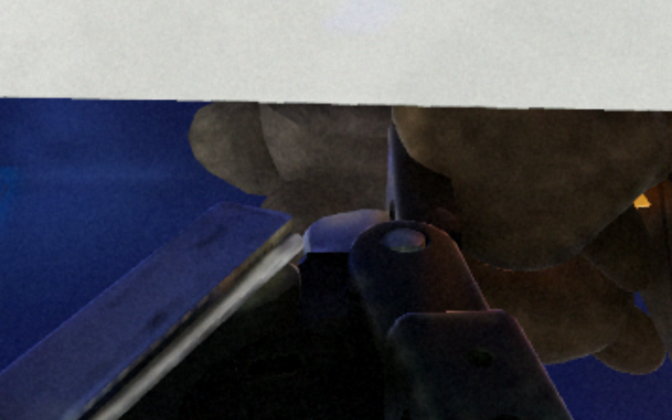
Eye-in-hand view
Quick one: depth of the spot at (543, 211)? [centimetres] Approx. 14.4 centimeters.
Tell me the distance from the camera to the spot at (565, 127). [centimetres] Approx. 14.2 centimeters.
How distant is the spot at (543, 211) from the spot at (565, 127)? [centimetres] Approx. 1.1 centimeters.
please estimate depth for the spot at (232, 36)
[centimetres] Approx. 7.4 centimeters.
Of the spot at (16, 153) and the spot at (608, 80), which has the smaller depth? The spot at (608, 80).
What's the camera's distance to the spot at (665, 132)? [centimetres] Approx. 14.5 centimeters.
